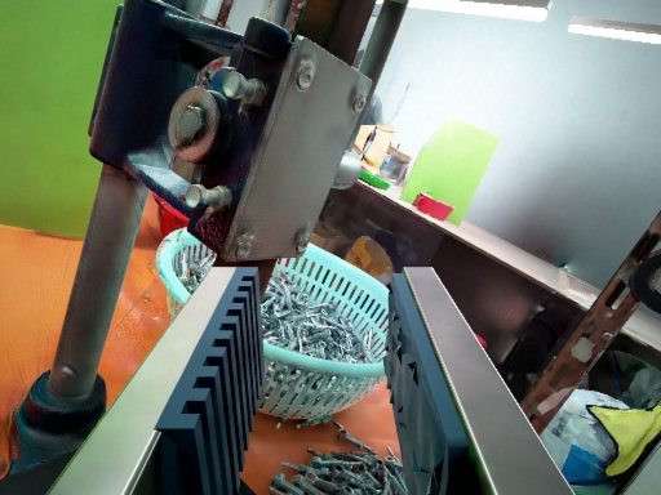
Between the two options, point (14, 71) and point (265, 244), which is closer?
point (265, 244)

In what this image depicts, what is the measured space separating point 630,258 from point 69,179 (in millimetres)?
633

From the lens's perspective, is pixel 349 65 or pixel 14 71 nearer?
pixel 349 65

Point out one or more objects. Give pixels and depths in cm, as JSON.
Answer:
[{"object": "light blue basket", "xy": [347, 273], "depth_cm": 60.0}, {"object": "lever press", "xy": [309, 112], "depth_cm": 16.9}]

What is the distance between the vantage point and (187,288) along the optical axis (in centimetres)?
44.7

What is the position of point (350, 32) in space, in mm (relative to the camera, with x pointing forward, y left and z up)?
(173, -8, 87)

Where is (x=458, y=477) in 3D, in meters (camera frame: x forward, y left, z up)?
(0.042, -0.013, -0.023)

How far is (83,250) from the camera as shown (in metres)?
0.257

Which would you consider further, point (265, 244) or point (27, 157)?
point (27, 157)

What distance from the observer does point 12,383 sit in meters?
0.322

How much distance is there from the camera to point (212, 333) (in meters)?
0.058

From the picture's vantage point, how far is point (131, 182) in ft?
0.800

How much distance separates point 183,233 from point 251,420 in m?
0.437

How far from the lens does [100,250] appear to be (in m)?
0.253

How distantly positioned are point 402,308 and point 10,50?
1.854 ft

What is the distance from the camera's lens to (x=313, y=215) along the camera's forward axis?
0.205 meters

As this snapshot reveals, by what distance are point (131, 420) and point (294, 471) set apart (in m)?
0.357

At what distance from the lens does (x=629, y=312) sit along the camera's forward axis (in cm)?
40.5
